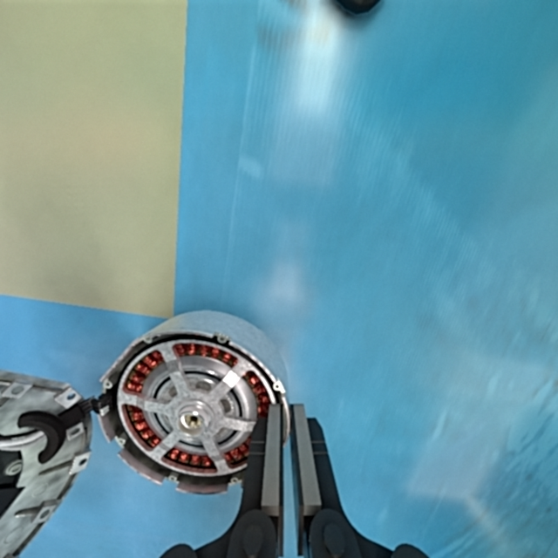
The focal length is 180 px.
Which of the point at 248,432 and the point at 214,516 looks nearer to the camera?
the point at 248,432

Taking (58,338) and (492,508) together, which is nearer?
(58,338)

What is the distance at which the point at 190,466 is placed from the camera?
0.105 meters

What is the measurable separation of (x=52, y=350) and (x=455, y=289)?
0.892 feet

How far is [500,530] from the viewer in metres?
0.162

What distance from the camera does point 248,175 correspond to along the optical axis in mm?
103

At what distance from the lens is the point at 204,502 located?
0.508ft

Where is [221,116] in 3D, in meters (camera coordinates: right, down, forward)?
(-0.030, -0.087, 0.097)

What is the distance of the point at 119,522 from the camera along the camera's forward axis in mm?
160

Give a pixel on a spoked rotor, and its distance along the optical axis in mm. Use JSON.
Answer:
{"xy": [205, 415], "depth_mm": 89}

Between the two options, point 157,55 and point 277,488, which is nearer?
point 277,488

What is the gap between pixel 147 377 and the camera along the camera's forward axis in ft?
0.308

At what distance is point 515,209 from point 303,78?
0.462ft

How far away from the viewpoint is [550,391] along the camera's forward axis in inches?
5.21

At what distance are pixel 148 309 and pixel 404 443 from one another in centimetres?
21.4

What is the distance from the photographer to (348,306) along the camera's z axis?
0.119 metres

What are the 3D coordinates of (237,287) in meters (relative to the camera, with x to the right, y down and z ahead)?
(-0.026, 0.005, 0.116)

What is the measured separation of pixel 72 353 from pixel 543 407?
341mm
